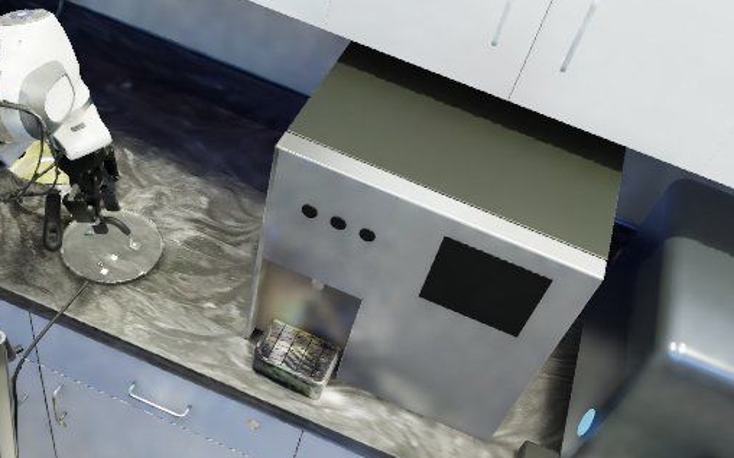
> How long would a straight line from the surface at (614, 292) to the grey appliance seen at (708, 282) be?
22.5 centimeters
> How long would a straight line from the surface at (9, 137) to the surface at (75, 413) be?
66.0 centimeters
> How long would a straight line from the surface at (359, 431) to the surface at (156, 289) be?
40.5 centimeters
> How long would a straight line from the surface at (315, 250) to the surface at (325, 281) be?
5.5 centimeters
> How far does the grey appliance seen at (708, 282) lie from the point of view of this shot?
102.9 centimeters
